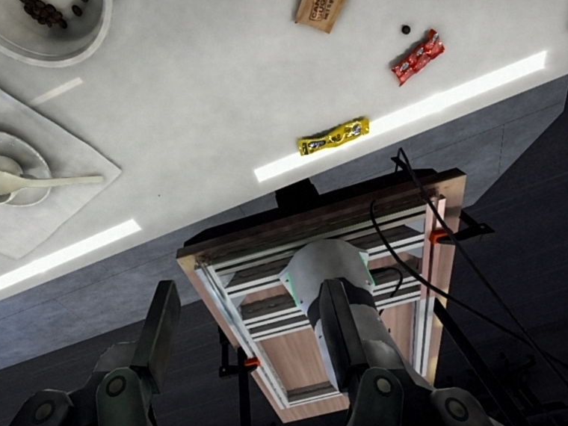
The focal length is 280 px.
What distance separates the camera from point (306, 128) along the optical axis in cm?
41.9

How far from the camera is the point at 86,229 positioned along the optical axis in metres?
0.452

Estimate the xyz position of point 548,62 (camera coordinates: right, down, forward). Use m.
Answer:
(0.365, -0.212, 0.429)

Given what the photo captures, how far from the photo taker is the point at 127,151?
387 millimetres

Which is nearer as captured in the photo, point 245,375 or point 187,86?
point 187,86

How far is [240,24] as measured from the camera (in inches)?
12.74

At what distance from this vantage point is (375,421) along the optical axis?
8.3 centimetres

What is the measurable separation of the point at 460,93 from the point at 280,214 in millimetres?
365

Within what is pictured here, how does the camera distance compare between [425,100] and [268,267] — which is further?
[268,267]

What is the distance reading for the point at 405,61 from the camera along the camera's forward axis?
37.9 cm

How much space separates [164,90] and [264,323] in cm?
55.9

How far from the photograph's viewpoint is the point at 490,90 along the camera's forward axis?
1.438 ft

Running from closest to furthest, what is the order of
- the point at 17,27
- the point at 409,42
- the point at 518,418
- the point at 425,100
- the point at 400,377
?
the point at 400,377 < the point at 17,27 < the point at 409,42 < the point at 425,100 < the point at 518,418

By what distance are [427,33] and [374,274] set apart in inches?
16.86

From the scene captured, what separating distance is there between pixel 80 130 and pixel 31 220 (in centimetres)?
19.3

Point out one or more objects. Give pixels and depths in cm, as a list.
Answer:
- brown sugar packet [324,14]: 32.7 cm
- red sauce packet [424,53]: 38.0 cm
- yellow sauce packet [344,131]: 42.7 cm

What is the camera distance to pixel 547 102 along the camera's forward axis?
1.478 metres

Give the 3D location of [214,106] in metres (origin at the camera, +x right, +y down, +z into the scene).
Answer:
(-0.096, -0.148, 0.374)
